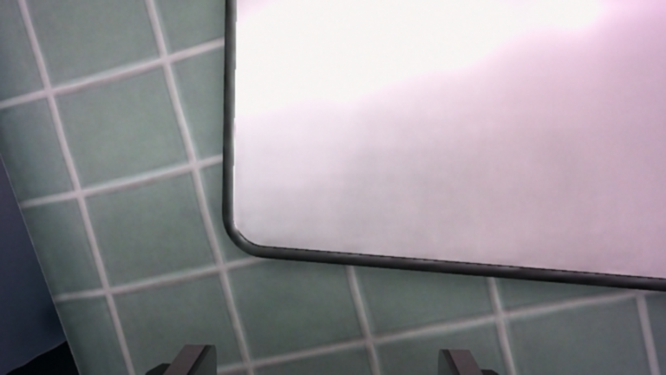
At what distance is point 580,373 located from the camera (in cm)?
21.3

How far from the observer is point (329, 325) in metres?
0.224

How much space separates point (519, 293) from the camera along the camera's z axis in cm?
21.3

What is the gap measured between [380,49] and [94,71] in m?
0.105

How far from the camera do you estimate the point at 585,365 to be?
8.37 inches

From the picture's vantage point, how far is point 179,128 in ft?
0.728

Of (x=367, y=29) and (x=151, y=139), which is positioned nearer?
(x=367, y=29)

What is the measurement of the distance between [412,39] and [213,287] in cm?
11.5

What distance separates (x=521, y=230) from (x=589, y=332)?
0.044 m

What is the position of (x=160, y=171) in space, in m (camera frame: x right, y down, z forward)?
(-0.063, -0.006, 0.225)

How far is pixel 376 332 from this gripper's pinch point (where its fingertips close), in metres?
0.075

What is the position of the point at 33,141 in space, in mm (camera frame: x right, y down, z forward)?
(-113, -18, 231)

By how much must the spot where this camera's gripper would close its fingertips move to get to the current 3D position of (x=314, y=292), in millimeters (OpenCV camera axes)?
(-5, -11, 74)

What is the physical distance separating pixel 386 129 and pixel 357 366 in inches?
3.47

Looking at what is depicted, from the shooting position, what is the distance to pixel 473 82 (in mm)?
200

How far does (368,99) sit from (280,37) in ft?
0.120

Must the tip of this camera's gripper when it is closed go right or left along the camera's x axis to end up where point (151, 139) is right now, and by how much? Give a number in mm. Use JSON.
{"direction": "left", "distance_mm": 65}

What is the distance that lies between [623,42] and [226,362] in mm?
178

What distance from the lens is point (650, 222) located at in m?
0.198

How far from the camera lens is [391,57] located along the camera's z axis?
203 millimetres

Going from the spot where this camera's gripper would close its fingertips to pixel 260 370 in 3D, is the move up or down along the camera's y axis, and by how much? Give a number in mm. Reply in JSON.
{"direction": "down", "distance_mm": 20}

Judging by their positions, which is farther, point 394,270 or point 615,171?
point 394,270

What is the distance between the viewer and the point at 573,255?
8.01 inches

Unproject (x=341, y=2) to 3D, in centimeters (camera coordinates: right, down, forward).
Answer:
(0.3, -6.1, 20.3)
